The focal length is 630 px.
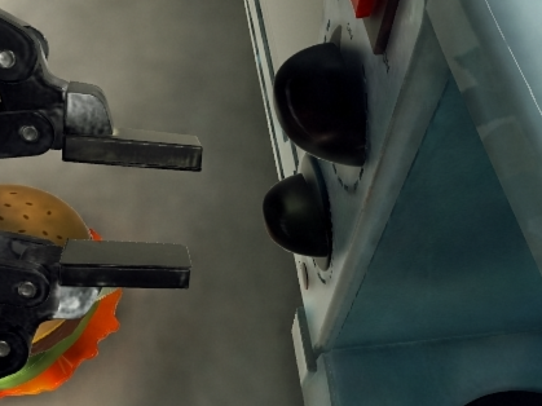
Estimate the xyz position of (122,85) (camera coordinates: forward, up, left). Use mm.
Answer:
(340, 62, 79)

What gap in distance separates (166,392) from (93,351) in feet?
0.11

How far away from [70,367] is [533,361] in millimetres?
173

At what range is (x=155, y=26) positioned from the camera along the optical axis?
0.36 m

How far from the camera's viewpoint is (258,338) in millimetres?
271

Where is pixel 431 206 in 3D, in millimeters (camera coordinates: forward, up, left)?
(143, -1, -36)

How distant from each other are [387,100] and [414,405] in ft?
0.44

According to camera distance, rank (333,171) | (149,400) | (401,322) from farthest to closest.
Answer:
(149,400), (401,322), (333,171)

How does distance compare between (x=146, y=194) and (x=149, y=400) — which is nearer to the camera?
(x=149, y=400)

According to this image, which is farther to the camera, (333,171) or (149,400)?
(149,400)

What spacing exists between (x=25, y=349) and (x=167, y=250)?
0.161 ft

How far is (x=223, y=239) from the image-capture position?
11.60 inches

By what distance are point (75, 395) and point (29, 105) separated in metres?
0.14

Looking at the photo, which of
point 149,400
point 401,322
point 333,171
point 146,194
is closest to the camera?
point 333,171

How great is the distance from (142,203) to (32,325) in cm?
12.5

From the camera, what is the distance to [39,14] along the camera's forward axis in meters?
0.36

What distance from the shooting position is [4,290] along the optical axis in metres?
0.17

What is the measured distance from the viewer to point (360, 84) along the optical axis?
5.46 inches

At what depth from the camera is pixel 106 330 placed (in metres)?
0.25

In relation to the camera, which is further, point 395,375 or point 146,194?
point 146,194

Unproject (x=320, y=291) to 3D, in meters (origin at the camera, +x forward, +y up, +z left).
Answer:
(0.211, -0.030, -0.016)

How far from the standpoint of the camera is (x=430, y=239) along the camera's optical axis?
15.8 centimetres

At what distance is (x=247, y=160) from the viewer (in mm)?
319
